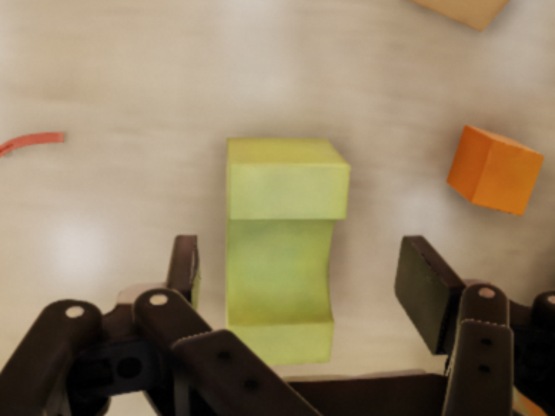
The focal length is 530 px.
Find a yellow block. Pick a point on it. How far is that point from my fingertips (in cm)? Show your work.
Where the fingertips would meet: pixel (296, 254), depth: about 17.0 cm
Yellow block: pixel (261, 281), depth: about 18.9 cm
Ahead = object depth - fingertip depth = 18.9 - 17.0 = 1.9 cm
Right of the fingertips: about -1.1 cm
Down from the fingertips: about 1.2 cm
Distance = sqrt(ahead^2 + right^2 + down^2) = sqrt(1.9^2 + (-1.1)^2 + 1.2^2) = 2.5 cm
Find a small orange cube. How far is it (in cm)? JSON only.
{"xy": [498, 184], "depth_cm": 18.0}
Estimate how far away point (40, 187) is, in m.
0.196
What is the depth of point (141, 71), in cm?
18.4
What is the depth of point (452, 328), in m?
0.128
